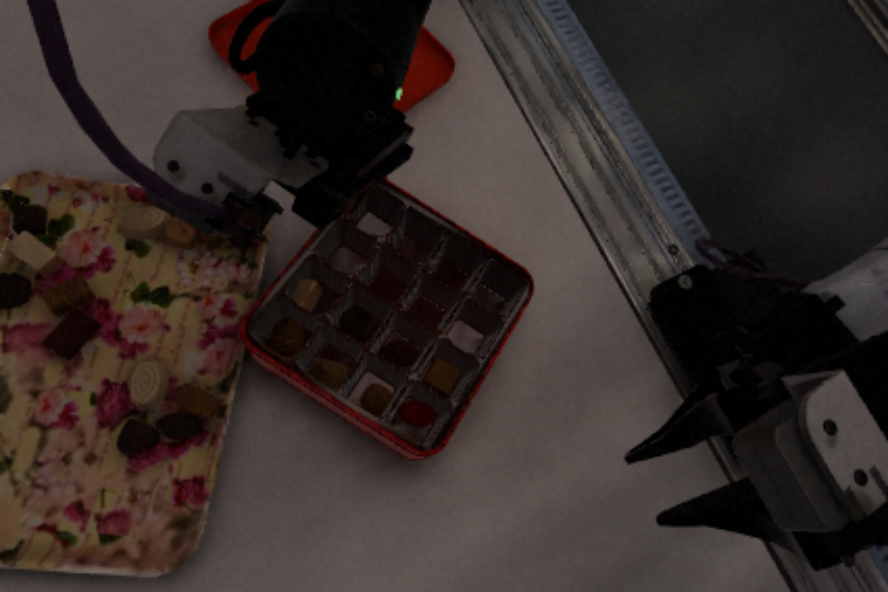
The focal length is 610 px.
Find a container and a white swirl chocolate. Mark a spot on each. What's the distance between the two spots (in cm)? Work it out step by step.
Container: at (411, 263), depth ≈ 53.0 cm
White swirl chocolate: at (146, 390), depth ≈ 47.5 cm
Difference across the image ≈ 22.3 cm
Depth difference = 53.0 - 47.5 = 5.5 cm
Total distance = √(difference across the image² + depth difference²) = √(22.3² + 5.5²) = 23.0 cm
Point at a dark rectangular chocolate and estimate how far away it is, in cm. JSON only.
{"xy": [78, 336], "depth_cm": 47.7}
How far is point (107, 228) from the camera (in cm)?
52.4
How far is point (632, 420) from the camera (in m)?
0.578
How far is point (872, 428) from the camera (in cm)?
23.3
